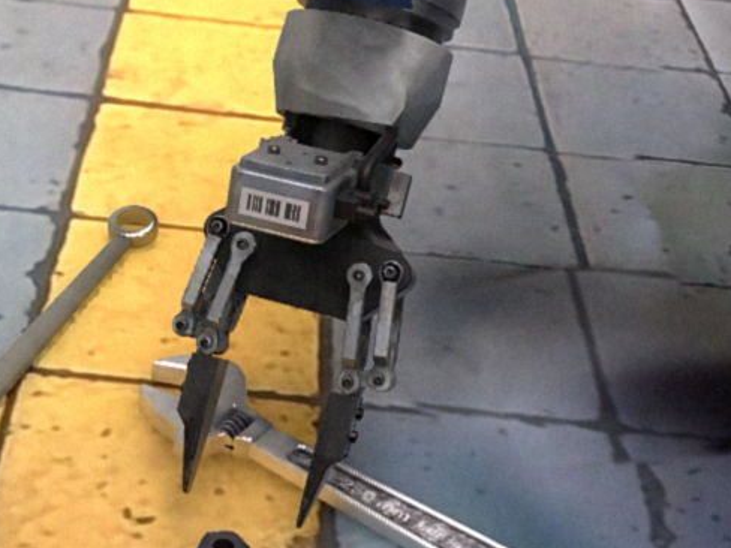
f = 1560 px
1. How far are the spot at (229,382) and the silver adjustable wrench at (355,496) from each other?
Close to 9.3 centimeters.
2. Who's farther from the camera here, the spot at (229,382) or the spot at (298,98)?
The spot at (229,382) lies farther out.
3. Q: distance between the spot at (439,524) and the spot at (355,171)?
They're about 18.0 centimeters apart.
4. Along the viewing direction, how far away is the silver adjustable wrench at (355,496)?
Its depth is about 72.4 centimeters.
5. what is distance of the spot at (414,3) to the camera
I'd say 65.6 centimeters.
